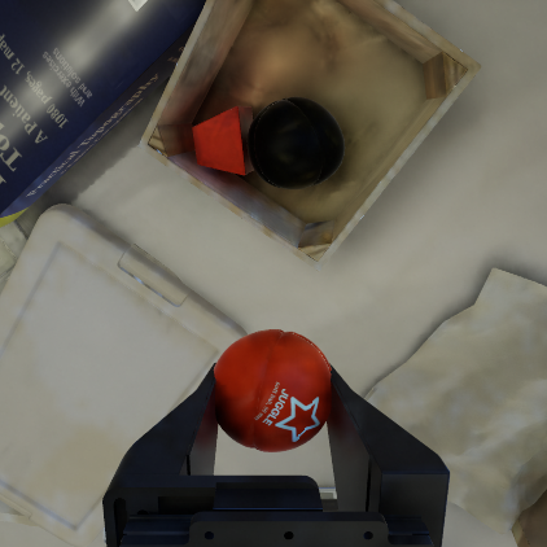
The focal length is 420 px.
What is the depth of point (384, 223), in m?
0.296
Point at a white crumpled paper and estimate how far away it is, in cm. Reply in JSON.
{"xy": [516, 333], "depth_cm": 28.7}
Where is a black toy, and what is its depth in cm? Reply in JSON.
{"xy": [280, 144], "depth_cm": 23.8}
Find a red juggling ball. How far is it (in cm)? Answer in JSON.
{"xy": [290, 385], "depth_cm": 16.8}
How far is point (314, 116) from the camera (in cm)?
23.9
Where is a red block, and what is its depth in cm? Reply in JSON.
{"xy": [218, 136], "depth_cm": 25.5}
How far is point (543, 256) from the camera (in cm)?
28.3
